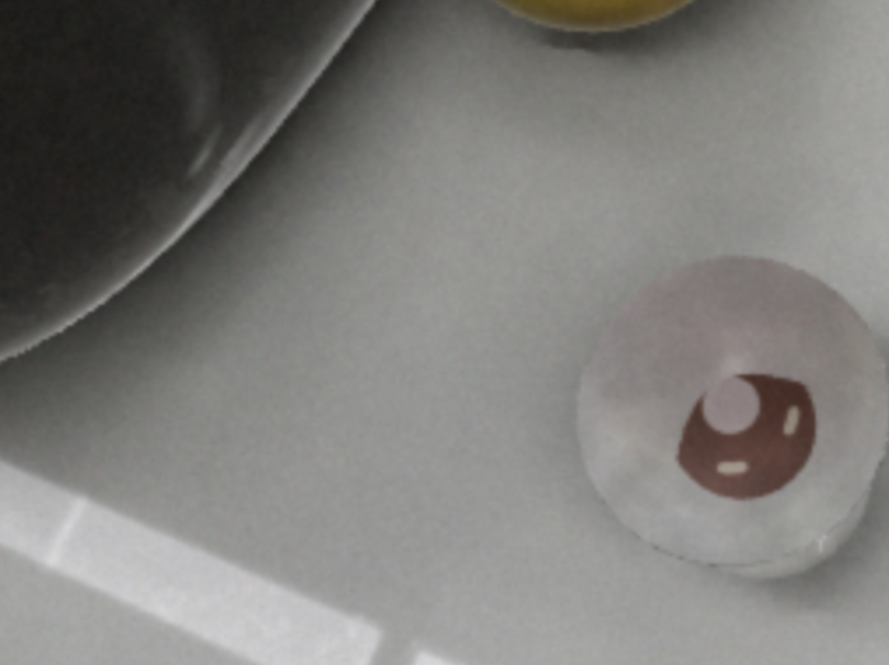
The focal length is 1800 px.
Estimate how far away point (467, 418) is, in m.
0.34
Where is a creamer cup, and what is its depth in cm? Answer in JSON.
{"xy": [775, 418], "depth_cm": 28.1}
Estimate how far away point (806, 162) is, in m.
0.35
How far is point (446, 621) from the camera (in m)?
0.33
